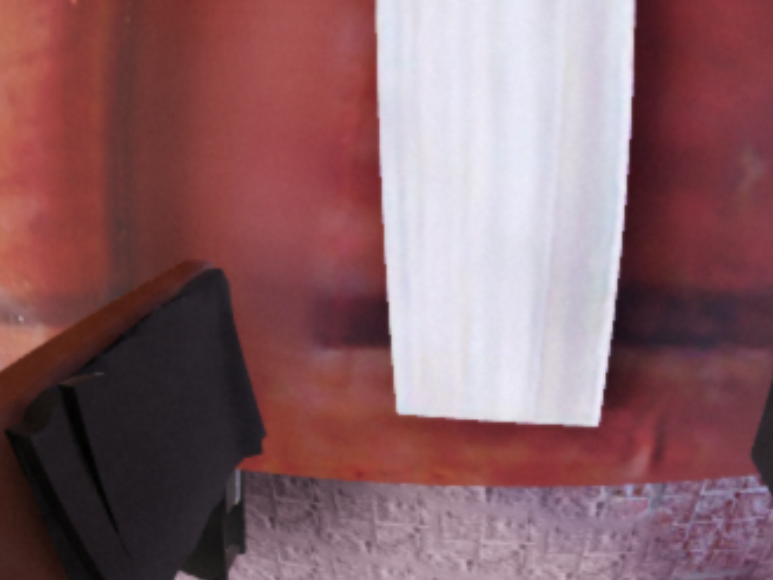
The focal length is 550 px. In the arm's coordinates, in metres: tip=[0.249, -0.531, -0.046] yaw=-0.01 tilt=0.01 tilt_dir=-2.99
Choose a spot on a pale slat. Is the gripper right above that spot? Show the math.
Pale slat: at (505, 74)
Where the gripper would land: (510, 277)
Gap right in the image ≈ -0.002 m
Gap up in the image ≈ 0.035 m
Image right, in the arm's axes = (cos(yaw), sin(yaw)) = (cos(-0.01), sin(-0.01)) = (1.000, -0.010)
Image up, in the arm's axes = (-sin(yaw), cos(yaw)) = (0.010, 1.000)
Move = gap right × image right + gap up × image up = -0.002 × (1.000, -0.010) + 0.035 × (0.010, 1.000) = (-0.002, 0.035) m
Goal = tip + move = (0.249, -0.531) + (-0.002, 0.035) = (0.247, -0.496) m
Distance to move = √((-0.002)² + 0.035²) = 0.035 m
Lined up (within 0.02 m)? 0.035 ≥ 0.02, so no
